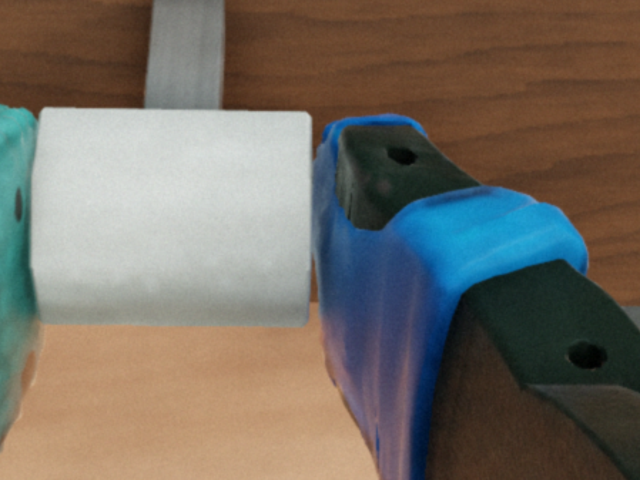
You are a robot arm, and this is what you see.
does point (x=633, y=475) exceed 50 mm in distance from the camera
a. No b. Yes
b

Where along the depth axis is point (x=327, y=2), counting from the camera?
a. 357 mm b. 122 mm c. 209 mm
b

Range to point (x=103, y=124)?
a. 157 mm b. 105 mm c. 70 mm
b

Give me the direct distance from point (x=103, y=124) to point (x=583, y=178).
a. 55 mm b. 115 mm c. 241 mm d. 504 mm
a

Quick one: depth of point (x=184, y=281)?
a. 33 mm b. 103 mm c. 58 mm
b

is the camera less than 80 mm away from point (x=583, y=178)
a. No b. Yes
a

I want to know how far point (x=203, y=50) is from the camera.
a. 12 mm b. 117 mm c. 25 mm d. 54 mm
b

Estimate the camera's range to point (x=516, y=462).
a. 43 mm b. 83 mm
b

